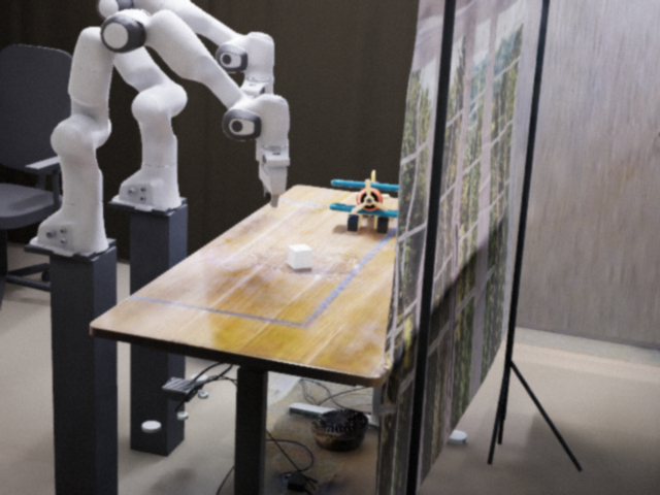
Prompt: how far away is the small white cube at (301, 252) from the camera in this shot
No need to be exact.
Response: 3.4 metres

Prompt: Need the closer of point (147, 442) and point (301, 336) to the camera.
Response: Point (301, 336)

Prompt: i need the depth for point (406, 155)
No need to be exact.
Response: 2.6 metres

